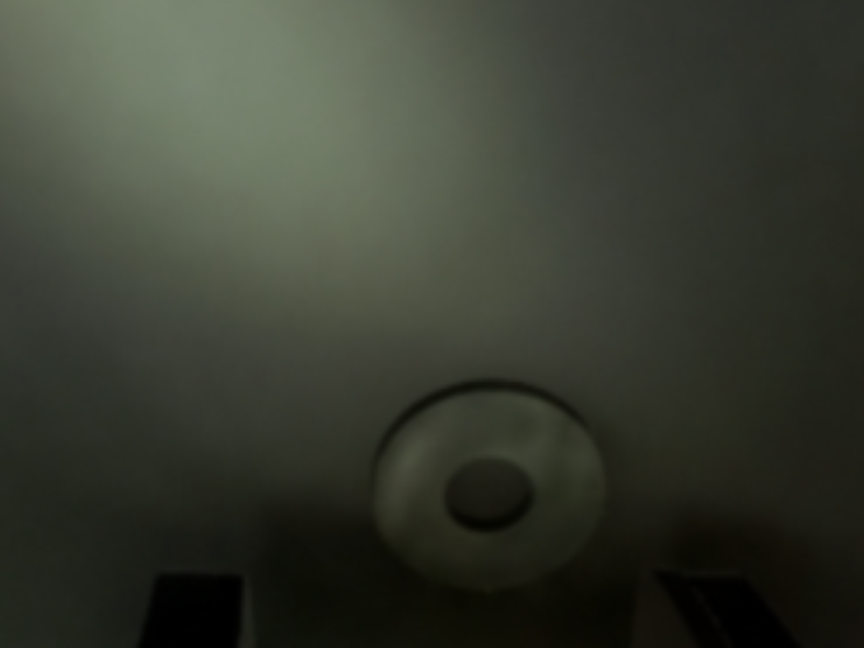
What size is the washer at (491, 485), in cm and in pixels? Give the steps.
Physical span ≈ 1.9 cm
Edge pixels: (370, 485), (607, 485)
Apparent span = 607 − 370 = 237 px
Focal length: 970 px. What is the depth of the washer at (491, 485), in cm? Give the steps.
Distance = focal length × physical span / apparent span = 970 × 1.9 / 237 = 7.8 cm
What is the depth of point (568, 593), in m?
0.087
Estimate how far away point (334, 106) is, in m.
0.065
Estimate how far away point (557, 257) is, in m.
0.071
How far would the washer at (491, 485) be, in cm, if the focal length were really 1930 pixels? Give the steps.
Distance = focal length × physical span / apparent span = 1930 × 1.9 / 237 = 15.5 cm
